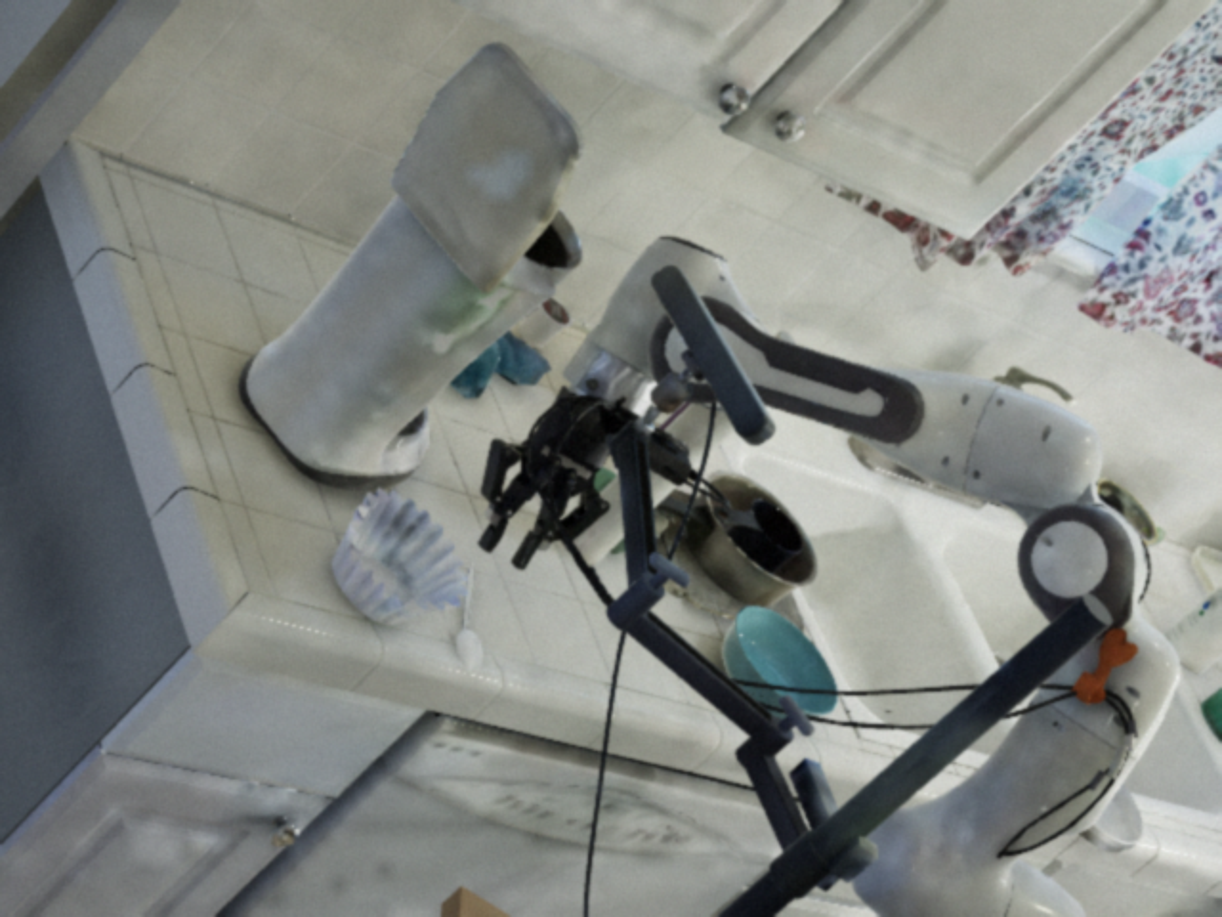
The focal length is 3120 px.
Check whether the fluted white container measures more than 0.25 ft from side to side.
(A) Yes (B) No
(A) Yes
